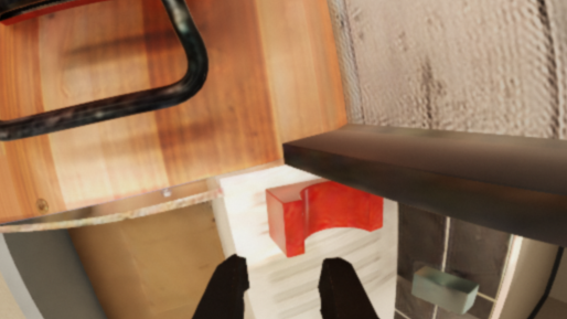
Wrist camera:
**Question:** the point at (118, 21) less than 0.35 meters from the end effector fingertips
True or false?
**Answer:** true

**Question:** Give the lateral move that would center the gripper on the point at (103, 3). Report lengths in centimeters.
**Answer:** left by 9.3 centimeters

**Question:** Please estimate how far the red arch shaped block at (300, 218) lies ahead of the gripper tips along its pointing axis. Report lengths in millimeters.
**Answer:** 23 millimeters

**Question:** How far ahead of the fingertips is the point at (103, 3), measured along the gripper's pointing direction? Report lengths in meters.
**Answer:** 0.057 meters

